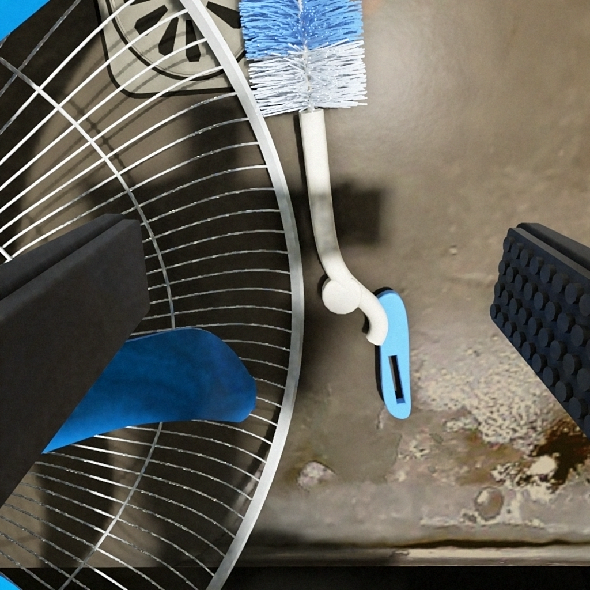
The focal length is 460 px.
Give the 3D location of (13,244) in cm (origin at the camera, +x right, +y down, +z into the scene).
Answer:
(-16.0, -2.9, 26.2)

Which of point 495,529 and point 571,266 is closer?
point 571,266

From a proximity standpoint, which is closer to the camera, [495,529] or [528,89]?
[528,89]

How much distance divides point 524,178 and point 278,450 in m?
0.206

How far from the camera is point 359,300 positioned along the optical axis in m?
0.250

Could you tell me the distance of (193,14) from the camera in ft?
0.581

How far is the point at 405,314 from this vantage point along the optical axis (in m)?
0.258

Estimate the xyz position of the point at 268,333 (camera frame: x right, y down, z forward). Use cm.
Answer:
(-1.6, 2.4, 28.1)

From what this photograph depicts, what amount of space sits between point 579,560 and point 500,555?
0.060m

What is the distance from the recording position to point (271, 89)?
202 millimetres

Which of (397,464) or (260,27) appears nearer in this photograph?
(260,27)

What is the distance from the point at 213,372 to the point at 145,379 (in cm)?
4.1

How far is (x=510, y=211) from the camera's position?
0.817 feet

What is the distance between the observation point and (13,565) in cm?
35.5

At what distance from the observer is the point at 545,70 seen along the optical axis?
8.76 inches

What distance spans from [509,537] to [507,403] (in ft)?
0.347

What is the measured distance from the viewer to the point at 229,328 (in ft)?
0.920
